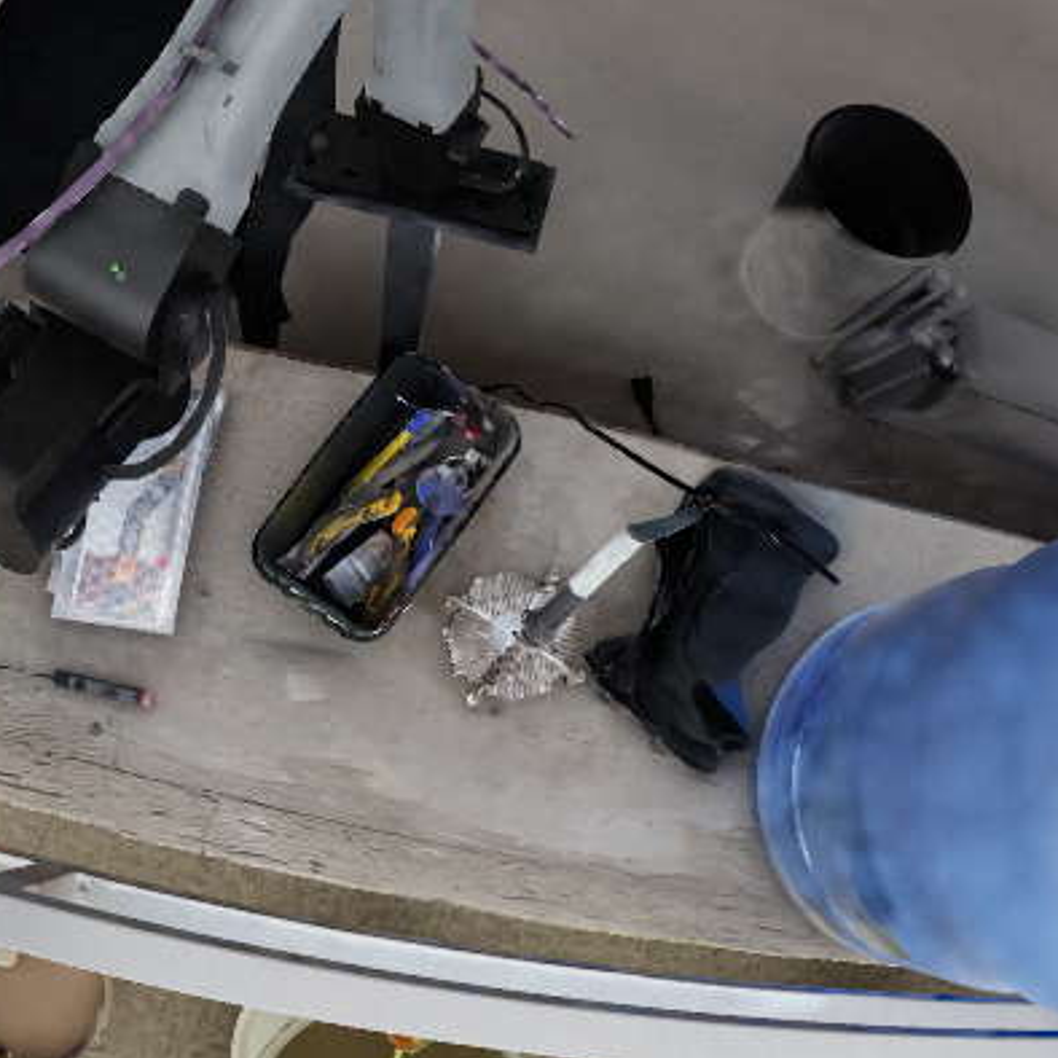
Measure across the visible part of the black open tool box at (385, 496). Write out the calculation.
True size ≈ 19.9 cm
Edges: (303, 609), (467, 384)
Apparent size = √((467 - 303)² + (609 - 384)²) = 278 px
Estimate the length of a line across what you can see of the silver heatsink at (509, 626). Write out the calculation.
True size ≈ 8.8 cm
Edges: (499, 572), (523, 694)
Apparent size = √((523 - 499)² + (694 - 572)²) = 124 px
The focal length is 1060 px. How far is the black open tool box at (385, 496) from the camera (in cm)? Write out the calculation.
Depth = focal length · true size / apparent size = 1060 · 19.9 / 278 = 75.9 cm
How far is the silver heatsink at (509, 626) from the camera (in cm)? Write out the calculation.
Depth = focal length · true size / apparent size = 1060 · 8.8 / 124 = 75.2 cm
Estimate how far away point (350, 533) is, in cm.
76.1
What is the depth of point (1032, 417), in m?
1.245
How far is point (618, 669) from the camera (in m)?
0.722
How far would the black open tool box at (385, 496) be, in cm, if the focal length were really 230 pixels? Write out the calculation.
Depth = focal length · true size / apparent size = 230 · 19.9 / 278 = 16.5 cm
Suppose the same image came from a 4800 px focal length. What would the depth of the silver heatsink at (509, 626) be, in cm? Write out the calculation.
Depth = focal length · true size / apparent size = 4800 · 8.8 / 124 = 340.6 cm
